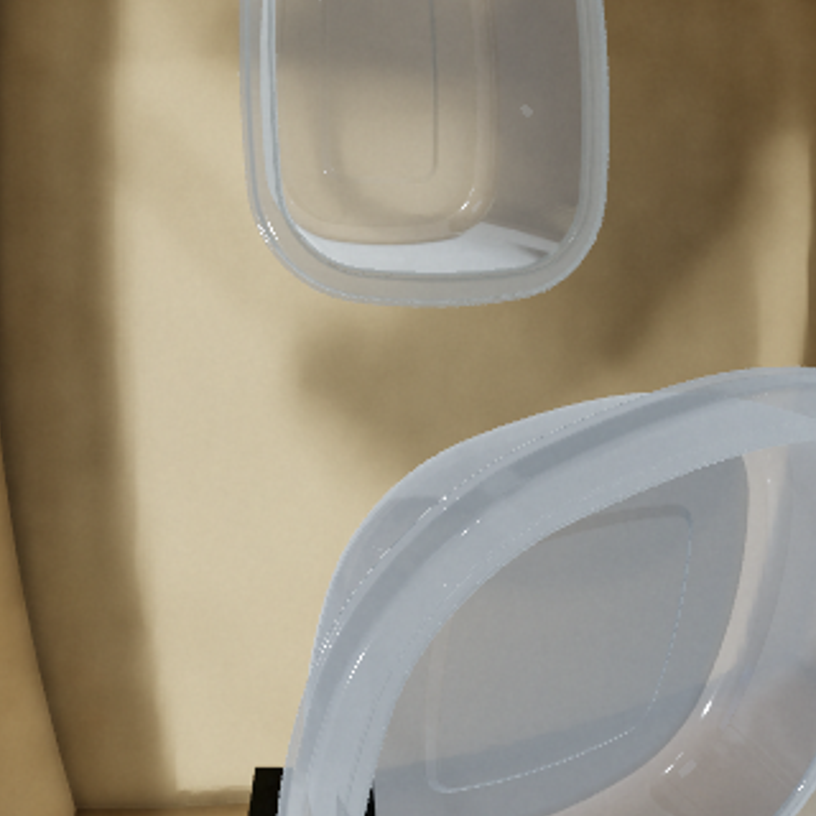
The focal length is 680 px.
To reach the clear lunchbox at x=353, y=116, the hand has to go right.
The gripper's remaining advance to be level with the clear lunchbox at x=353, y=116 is 15.2 cm.
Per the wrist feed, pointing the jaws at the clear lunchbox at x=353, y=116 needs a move up.
